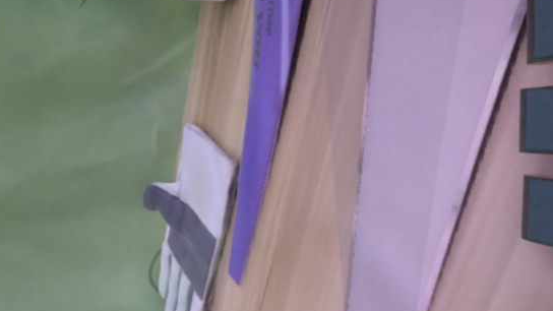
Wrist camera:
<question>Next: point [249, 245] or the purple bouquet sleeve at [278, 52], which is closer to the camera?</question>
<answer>purple bouquet sleeve at [278, 52]</answer>
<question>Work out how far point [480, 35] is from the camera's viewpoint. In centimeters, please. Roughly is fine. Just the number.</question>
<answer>21</answer>
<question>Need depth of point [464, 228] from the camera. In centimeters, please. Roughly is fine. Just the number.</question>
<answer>23</answer>
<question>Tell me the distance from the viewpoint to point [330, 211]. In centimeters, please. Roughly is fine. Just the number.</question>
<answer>31</answer>
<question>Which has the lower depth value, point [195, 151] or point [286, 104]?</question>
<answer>point [286, 104]</answer>
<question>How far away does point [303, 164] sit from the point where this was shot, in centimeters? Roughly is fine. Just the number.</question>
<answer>34</answer>
